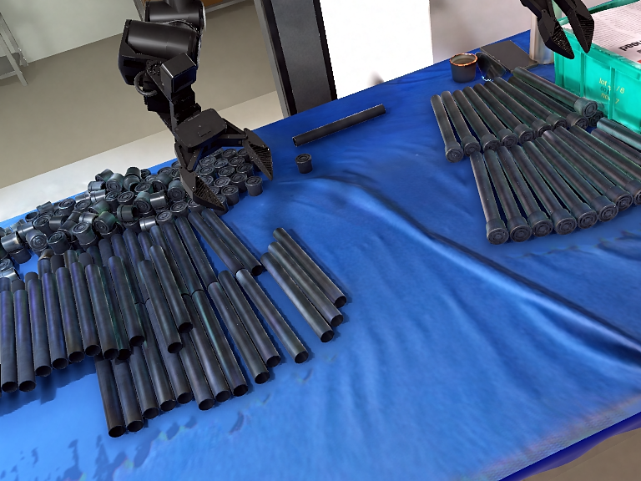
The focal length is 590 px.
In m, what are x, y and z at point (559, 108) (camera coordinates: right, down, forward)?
(0.490, -0.271, 1.204)

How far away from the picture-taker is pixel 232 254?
1054 millimetres

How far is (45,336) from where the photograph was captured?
0.929 meters

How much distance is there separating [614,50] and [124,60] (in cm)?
89.3

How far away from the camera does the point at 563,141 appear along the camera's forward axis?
113.7cm

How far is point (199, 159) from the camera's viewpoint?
0.973 m

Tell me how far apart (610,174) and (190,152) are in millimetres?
721

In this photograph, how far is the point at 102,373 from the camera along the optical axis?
35.07 inches

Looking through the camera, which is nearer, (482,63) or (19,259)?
(19,259)

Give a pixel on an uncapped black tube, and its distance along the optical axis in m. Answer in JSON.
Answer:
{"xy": [154, 359], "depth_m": 0.893}

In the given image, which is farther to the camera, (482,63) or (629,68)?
(482,63)

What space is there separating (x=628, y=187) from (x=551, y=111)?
30.2 cm

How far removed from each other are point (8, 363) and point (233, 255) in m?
0.388

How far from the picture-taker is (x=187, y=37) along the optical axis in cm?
100.6

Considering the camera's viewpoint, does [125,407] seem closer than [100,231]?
Yes

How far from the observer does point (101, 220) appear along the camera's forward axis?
1139mm

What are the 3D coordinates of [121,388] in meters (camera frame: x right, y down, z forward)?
(-0.292, 0.217, 0.862)

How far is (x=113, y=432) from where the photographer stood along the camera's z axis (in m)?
0.828
